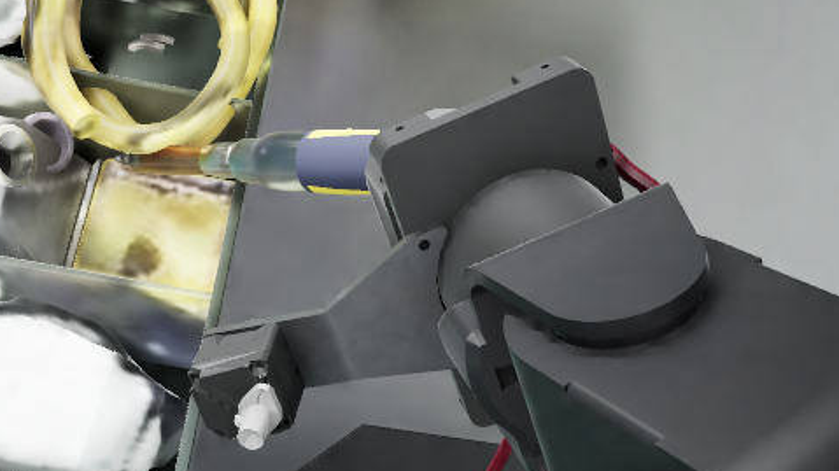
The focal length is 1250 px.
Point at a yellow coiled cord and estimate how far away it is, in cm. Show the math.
Pixel: (53, 27)
Opposite edges: (21, 38), (271, 38)
Size in the image = 271 - 21 = 250 px
Physical size ≈ 10.6 cm
Depth = focal length * physical size / size in the image = 1250 * 10.6 / 250 = 53.0 cm
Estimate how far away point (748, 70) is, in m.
1.635
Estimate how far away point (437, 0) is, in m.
1.629
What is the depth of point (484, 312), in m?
0.317
